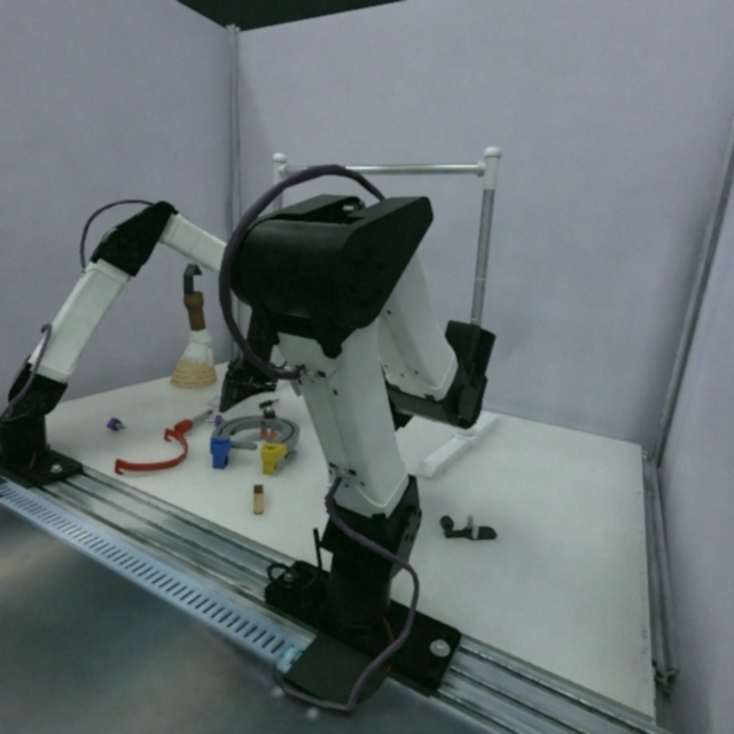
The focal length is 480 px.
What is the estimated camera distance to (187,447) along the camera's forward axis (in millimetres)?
822

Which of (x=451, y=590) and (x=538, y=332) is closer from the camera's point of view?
(x=451, y=590)

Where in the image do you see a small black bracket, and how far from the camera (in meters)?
[470,528], 0.654 meters

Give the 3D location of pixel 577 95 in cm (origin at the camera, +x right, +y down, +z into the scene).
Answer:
(42.7, -55.0, 96.7)

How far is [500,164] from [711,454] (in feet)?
2.51

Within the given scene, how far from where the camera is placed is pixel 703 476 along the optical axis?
552 millimetres

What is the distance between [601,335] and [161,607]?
3.134ft

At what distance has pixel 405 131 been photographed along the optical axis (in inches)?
45.38

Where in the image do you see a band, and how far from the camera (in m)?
[179, 438], 0.855 m

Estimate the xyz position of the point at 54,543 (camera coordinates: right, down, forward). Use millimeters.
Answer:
(-371, 209, 566)

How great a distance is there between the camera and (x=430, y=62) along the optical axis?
1.09m

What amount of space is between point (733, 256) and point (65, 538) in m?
0.97

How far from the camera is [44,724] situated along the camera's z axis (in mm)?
361

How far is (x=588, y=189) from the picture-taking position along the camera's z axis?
38.95 inches

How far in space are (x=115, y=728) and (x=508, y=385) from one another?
3.208ft

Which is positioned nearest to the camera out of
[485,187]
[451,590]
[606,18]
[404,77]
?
[451,590]

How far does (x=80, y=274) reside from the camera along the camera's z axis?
108.6 centimetres

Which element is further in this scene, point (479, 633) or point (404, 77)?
point (404, 77)

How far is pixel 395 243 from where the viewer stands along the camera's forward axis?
0.31 metres
